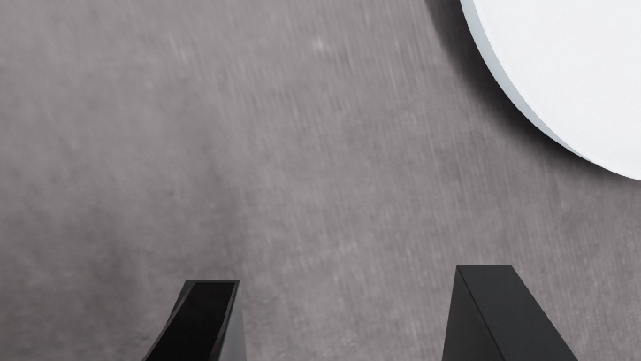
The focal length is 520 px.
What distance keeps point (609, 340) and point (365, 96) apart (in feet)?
0.50

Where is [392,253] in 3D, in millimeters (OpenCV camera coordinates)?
(27, 27, 193)

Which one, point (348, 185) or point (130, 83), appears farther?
point (348, 185)

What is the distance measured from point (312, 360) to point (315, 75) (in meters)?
0.10

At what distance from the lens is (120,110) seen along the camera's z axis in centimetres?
16.4

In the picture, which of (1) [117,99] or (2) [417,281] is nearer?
(1) [117,99]

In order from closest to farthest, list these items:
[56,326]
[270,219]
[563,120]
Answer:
[56,326] → [270,219] → [563,120]

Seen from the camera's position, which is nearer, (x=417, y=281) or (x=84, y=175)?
(x=84, y=175)

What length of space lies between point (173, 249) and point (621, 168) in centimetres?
17.5

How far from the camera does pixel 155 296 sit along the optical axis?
164 millimetres

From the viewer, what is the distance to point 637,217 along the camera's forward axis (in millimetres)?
236

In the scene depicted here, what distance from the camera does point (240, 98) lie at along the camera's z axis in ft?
0.58

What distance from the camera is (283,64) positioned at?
0.18 meters

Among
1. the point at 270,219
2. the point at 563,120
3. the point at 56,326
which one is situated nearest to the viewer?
the point at 56,326

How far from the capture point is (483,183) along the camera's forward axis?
20.8 cm

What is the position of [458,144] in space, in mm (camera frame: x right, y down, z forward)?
(54, -14, 205)

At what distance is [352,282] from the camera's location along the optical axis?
0.614 ft

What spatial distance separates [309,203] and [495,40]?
101mm

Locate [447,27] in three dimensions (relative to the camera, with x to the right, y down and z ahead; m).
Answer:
(0.050, -0.060, 0.207)

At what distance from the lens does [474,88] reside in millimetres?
209

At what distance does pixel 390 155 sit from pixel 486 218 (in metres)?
0.05

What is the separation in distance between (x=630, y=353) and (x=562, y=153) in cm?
9.4

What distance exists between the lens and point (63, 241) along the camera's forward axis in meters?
0.16
